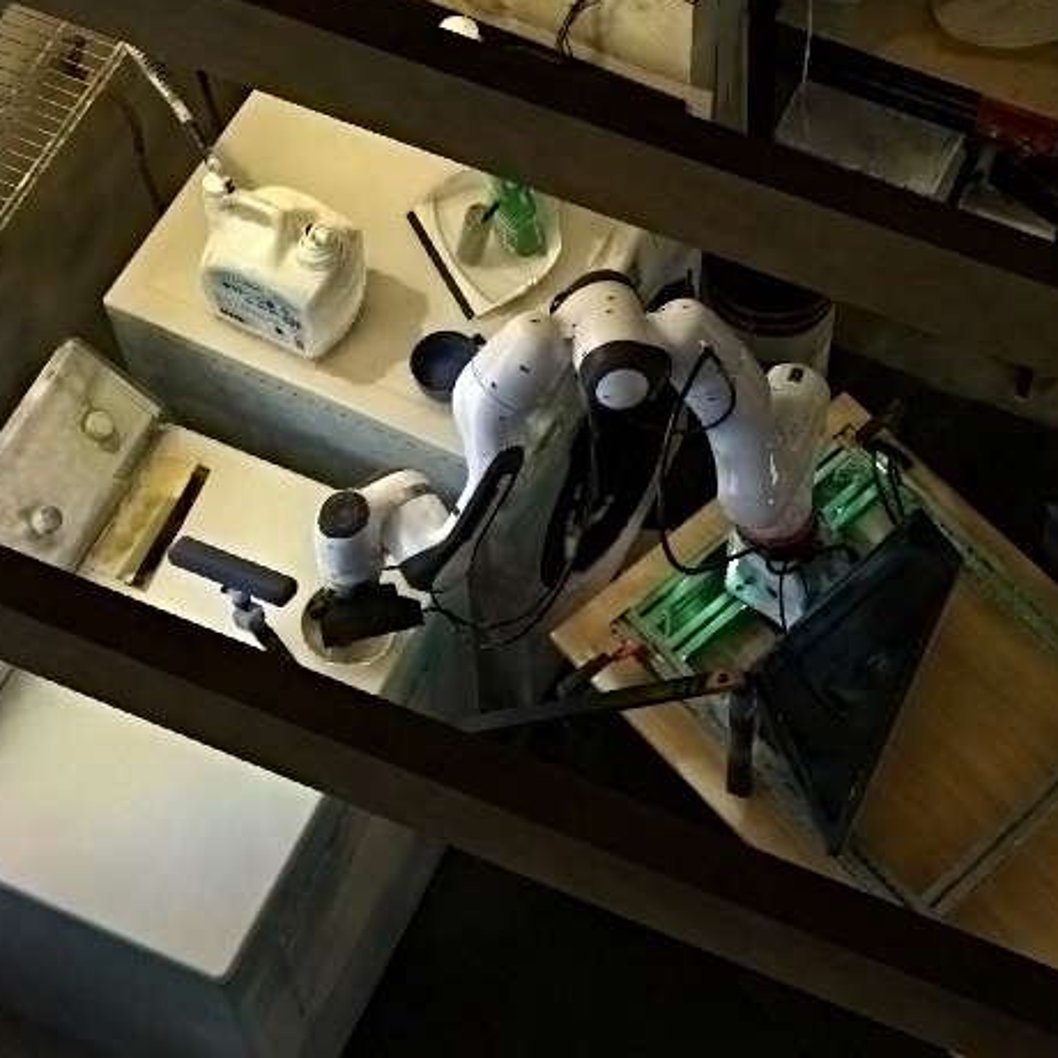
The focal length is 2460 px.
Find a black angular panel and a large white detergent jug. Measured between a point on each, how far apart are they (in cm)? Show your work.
Black angular panel: at (824, 767), depth ≈ 343.3 cm
Large white detergent jug: at (316, 254), depth ≈ 359.2 cm
Offset across the image ≈ 103.2 cm
Depth offset = 359.2 − 343.3 = 15.9 cm
Distance = √(offset across the image² + depth offset²) = √(103.2² + 15.9²) = 104.4 cm
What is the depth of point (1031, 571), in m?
3.796
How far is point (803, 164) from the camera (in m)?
2.155
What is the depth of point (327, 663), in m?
3.572
